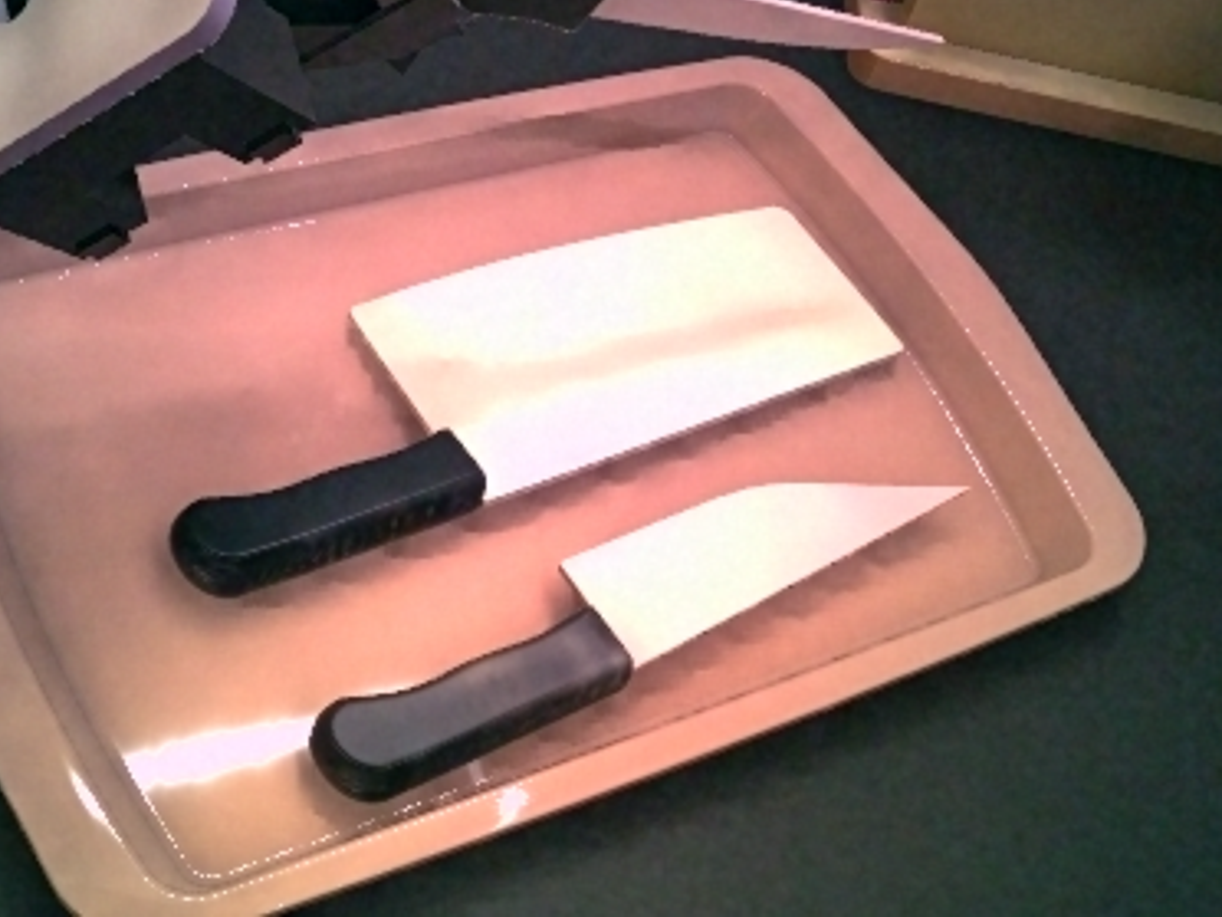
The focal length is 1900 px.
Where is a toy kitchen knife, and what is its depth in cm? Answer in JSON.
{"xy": [668, 566], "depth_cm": 33.9}
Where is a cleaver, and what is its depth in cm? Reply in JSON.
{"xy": [546, 366], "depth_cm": 36.6}
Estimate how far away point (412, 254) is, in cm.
38.4
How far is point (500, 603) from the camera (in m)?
0.338
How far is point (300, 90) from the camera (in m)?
0.204
